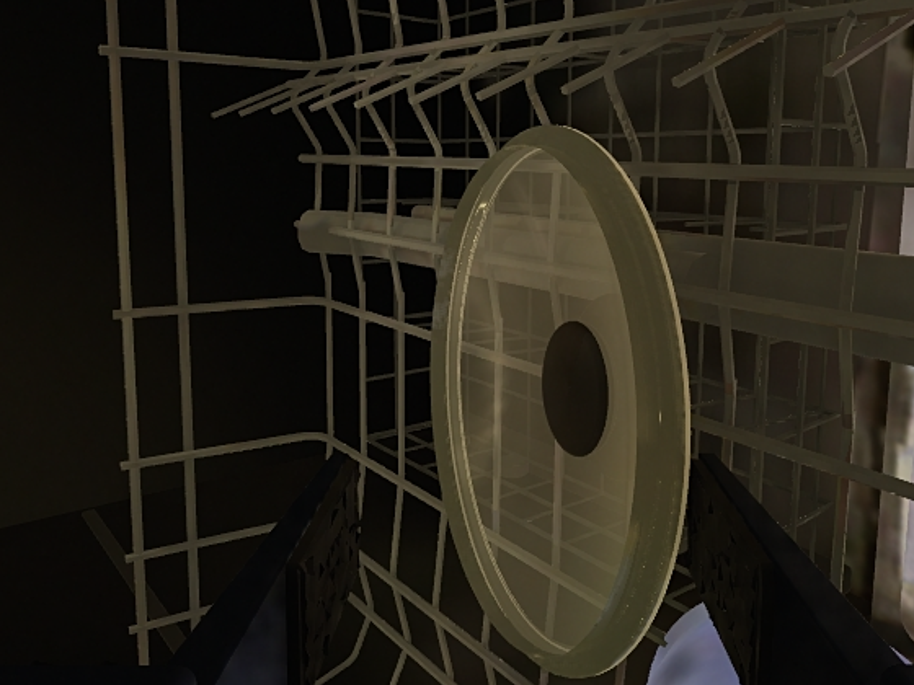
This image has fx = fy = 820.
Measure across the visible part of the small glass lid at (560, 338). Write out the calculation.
True size ≈ 14.8 cm
Edge pixels: (560, 125), (560, 675)
Size in pixels = 675 - 125 = 550 px
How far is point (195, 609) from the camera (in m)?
0.422
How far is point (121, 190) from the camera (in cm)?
37.6
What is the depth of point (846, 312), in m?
0.198
